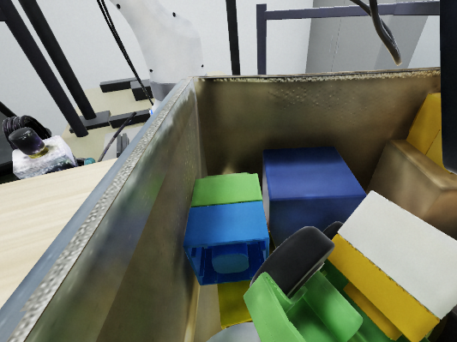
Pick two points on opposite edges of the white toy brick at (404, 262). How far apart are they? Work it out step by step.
Real size ≈ 3.3 cm
Edge pixels: (364, 312), (434, 227)
Size in pixels = √((434 − 364)² + (312 − 227)²) = 110 px
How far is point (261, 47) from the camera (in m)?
0.685
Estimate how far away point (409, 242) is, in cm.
6.1
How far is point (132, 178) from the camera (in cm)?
4.7
